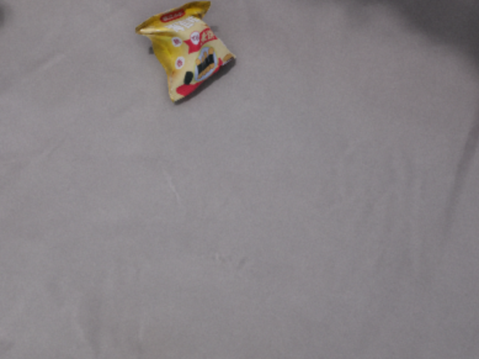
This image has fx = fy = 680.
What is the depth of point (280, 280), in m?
0.585
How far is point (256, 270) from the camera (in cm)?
58.5
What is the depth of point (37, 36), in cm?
64.5
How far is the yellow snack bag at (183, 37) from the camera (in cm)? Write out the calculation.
Actual size ≈ 7.4 cm
Edges: (169, 10), (205, 78)
Size in the image = √((205 − 169)² + (78 − 10)²) = 77 px
Depth = focal length × actual size ÷ size in the image = 680 × 7.4 ÷ 77 = 65.4 cm
